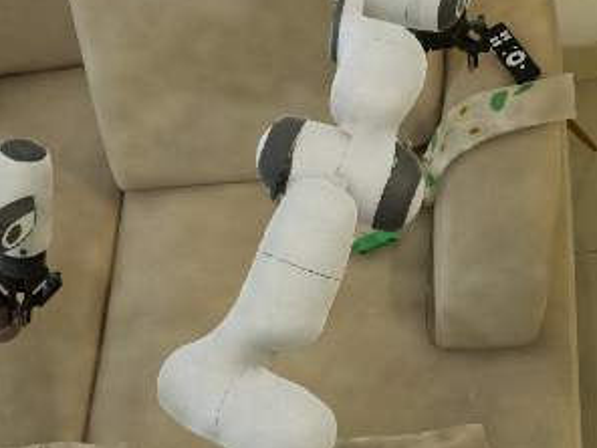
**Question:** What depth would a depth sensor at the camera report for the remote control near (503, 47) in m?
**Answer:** about 3.27 m

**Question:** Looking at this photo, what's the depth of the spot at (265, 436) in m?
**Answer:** about 2.49 m

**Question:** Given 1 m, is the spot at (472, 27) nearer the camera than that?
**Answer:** no

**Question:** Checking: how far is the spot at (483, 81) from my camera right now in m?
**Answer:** about 3.26 m

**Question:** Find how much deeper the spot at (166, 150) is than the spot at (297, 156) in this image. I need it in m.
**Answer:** about 0.85 m

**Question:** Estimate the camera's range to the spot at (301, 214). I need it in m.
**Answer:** about 2.51 m

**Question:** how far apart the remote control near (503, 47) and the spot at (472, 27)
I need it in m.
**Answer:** about 0.20 m

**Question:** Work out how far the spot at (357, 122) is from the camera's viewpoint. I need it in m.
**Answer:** about 2.60 m

